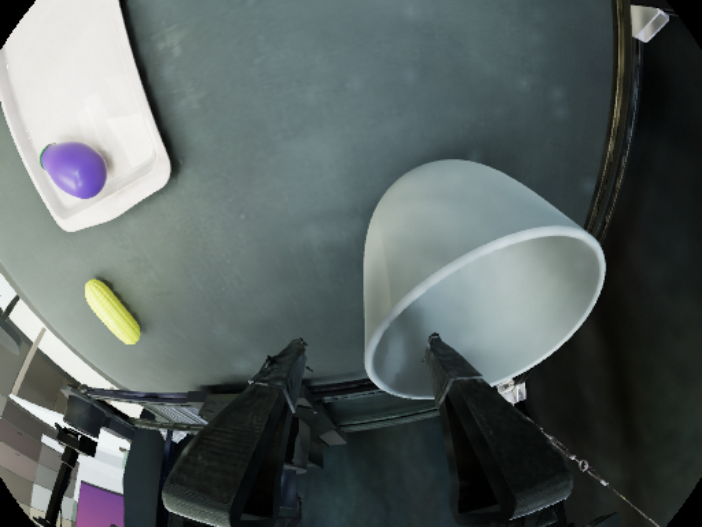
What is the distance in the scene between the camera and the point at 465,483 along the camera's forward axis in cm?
7.3

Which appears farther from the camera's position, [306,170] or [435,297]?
[435,297]

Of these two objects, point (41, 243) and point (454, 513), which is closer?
point (454, 513)

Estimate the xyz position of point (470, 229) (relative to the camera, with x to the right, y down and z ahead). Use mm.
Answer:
(39, -11, 85)

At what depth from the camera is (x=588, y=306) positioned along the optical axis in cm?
11.1

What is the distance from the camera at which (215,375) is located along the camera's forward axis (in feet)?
1.09

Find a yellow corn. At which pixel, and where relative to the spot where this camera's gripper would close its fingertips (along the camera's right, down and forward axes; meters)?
(119, 325), offset (-0.244, 0.030, 0.098)

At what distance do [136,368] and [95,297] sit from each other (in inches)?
8.00

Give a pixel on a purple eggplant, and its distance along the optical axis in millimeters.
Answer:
(71,165), 106 millimeters

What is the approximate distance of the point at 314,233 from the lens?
201 mm

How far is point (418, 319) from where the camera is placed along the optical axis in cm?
18.9

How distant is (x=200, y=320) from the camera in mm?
255

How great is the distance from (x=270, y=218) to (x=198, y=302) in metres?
0.12

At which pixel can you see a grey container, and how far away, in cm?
(473,249), 7.9 cm

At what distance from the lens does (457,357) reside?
97 mm

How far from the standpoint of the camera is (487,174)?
113 millimetres

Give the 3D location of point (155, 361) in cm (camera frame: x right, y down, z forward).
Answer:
(-26.9, 13.5, 30.8)

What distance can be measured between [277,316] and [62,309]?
316mm

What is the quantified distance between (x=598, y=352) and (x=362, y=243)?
1.062 ft
